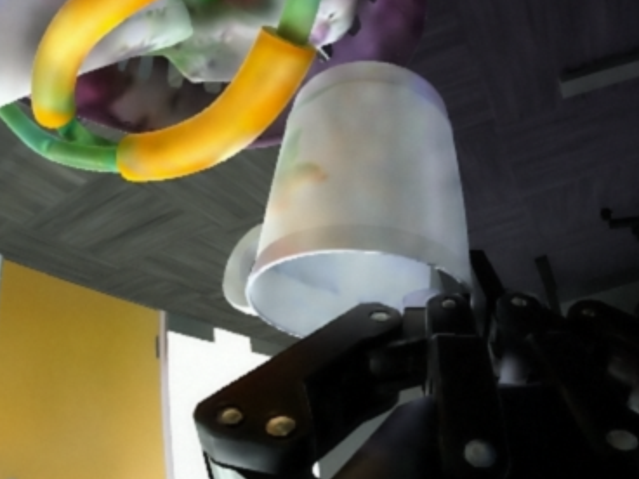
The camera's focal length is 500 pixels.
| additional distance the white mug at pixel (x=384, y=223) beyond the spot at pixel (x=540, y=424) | 48 millimetres |
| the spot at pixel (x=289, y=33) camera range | 116 millimetres |
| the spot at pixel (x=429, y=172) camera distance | 145 millimetres |
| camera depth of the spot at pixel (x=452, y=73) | 1123 millimetres |
